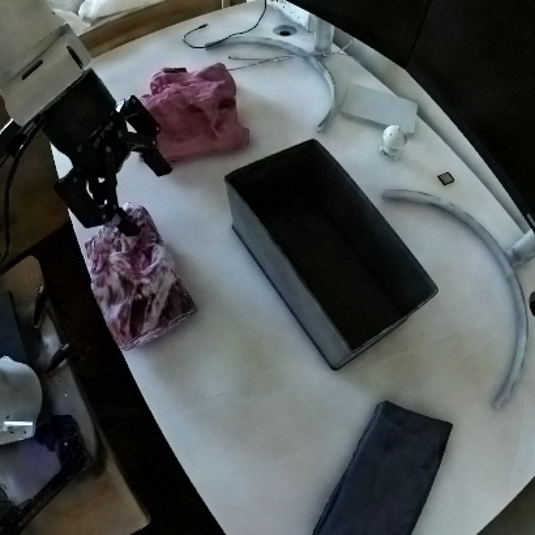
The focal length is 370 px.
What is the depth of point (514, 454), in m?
0.470
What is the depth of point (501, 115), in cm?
37.3
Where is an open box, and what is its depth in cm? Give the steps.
Location: (330, 264)
Edge pixels: (262, 157), (388, 333)
Size in pixels = sqrt((388 - 262)^2 + (333 - 157)^2) = 216 px
True size ≈ 31.9 cm
Depth = focal length * true size / size in pixels = 370 * 31.9 / 216 = 54.6 cm
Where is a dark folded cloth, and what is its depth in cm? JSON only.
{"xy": [389, 475], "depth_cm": 43.2}
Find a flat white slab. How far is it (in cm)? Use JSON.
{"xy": [398, 114], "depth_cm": 70.5}
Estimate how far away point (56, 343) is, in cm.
68.4
